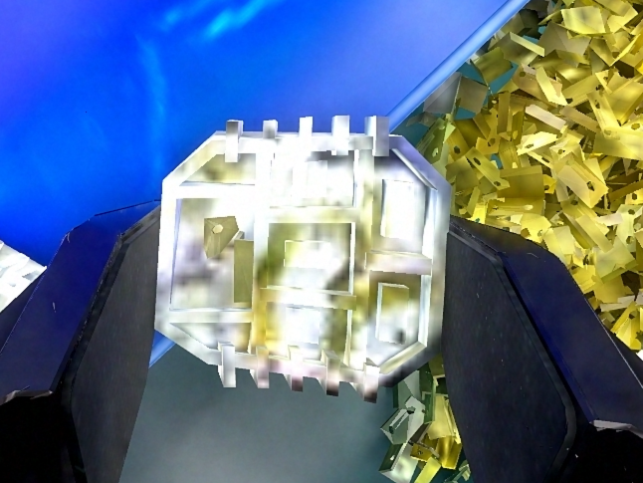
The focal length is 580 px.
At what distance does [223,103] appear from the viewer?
119 mm

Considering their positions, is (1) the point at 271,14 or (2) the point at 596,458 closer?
(2) the point at 596,458

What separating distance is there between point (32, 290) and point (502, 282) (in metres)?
0.058

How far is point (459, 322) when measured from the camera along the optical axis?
87mm

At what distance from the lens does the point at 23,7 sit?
0.112 m

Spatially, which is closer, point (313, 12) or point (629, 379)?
point (629, 379)

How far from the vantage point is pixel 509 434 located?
70 millimetres

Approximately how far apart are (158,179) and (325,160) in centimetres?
4.3

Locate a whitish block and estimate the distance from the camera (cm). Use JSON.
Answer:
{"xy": [362, 285], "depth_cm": 9.5}

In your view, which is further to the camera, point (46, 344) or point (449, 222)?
point (449, 222)

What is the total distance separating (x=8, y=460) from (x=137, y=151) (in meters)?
0.077

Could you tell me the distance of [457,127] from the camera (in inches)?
6.07

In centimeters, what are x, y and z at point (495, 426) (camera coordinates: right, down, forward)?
(2.0, 2.2, 7.4)

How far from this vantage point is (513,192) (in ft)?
0.485

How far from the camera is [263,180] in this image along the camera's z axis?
0.092m

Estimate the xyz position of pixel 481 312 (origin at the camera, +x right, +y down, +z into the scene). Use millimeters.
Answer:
(20, 9, 79)

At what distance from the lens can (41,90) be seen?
115 millimetres

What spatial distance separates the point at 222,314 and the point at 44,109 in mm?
62
